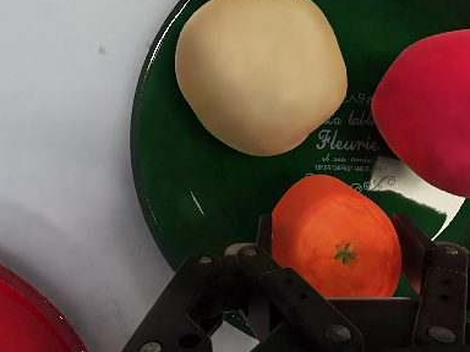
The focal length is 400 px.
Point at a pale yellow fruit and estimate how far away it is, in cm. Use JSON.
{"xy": [242, 67], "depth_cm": 17.4}
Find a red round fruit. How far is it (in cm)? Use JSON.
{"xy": [435, 117], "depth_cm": 16.3}
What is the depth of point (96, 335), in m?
0.24
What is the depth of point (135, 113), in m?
0.21
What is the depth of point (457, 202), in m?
0.23
